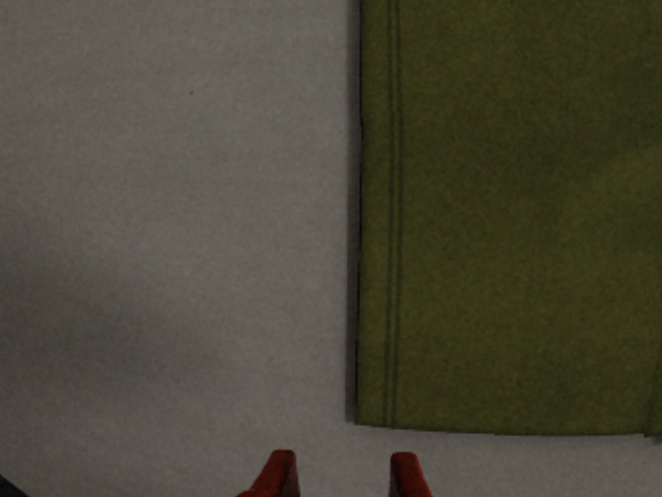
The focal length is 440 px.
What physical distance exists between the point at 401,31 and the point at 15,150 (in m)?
0.297

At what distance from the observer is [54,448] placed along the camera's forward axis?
11.06 inches

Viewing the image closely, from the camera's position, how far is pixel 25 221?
0.277m

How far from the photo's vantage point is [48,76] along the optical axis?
0.883ft

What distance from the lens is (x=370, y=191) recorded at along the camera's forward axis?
197 mm

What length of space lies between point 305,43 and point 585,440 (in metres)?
0.243

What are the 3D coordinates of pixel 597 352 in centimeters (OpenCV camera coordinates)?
(11.6, 5.0, 16.9)

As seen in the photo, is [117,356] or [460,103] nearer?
[460,103]

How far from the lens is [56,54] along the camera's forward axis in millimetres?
267

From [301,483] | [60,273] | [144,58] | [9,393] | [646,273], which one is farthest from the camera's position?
[9,393]

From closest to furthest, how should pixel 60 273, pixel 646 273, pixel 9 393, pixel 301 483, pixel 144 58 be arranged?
pixel 646 273, pixel 301 483, pixel 144 58, pixel 60 273, pixel 9 393

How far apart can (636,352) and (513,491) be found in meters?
0.091

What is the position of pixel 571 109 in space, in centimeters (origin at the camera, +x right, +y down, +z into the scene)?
(10.6, -5.9, 16.9)

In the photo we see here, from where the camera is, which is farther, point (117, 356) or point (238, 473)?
point (117, 356)

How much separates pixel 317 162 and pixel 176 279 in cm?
10.1

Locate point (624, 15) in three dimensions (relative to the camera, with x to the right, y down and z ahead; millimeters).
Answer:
(138, -107, 155)

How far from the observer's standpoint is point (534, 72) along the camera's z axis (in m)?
0.173

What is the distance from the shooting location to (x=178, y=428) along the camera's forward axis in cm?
24.1

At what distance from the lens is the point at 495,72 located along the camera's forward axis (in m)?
0.179

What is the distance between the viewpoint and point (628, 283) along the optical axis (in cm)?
16.3

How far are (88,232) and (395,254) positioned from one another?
0.632 feet

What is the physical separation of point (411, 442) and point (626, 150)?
16.9cm
